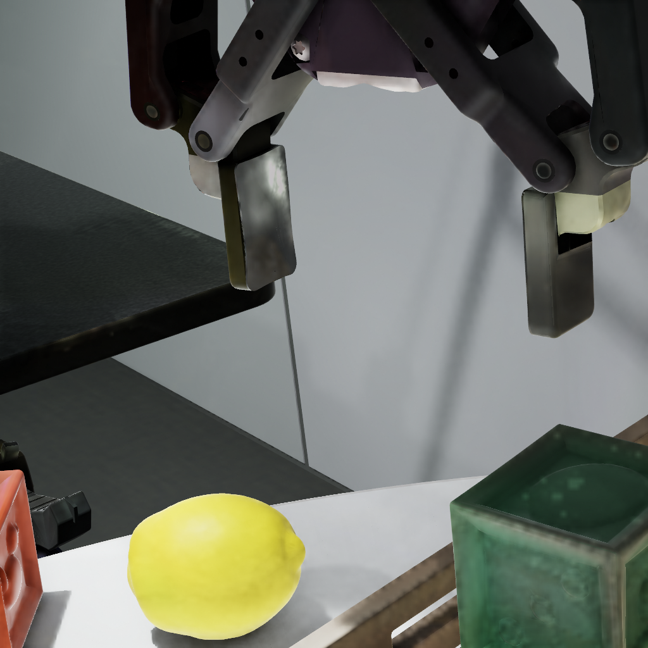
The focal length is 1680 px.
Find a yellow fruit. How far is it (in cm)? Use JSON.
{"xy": [196, 576], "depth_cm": 57.2}
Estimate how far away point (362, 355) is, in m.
2.119
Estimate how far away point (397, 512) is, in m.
0.676
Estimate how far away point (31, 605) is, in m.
0.629
